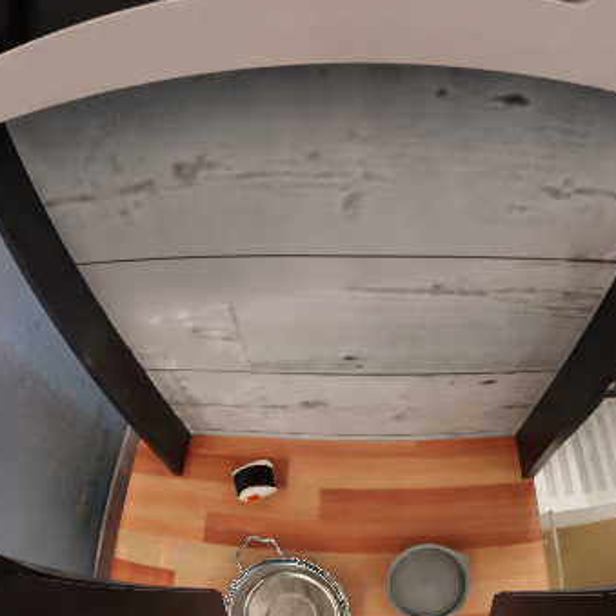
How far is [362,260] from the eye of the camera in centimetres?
21.1

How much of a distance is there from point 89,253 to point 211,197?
3.54 inches

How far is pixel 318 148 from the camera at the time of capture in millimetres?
166

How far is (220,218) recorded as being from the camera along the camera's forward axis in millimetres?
200

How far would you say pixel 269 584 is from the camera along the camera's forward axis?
30.4 centimetres

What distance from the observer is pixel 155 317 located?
0.867 feet

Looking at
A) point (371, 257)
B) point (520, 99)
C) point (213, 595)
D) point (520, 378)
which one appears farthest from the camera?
point (520, 378)

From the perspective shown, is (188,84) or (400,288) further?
(400,288)

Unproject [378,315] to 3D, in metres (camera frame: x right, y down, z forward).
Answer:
(0.041, 0.004, 0.242)

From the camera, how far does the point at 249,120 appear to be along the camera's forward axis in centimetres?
16.0

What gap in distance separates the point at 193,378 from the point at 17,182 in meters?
0.194

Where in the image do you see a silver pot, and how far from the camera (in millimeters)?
[282,596], 296 millimeters

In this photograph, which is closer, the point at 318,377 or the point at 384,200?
the point at 384,200

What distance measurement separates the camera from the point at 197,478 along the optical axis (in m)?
0.374

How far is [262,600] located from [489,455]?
243 mm

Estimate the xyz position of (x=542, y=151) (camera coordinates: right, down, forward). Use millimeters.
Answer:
(97, -67, 152)

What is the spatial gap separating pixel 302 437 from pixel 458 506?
0.157 meters

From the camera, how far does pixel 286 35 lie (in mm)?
101
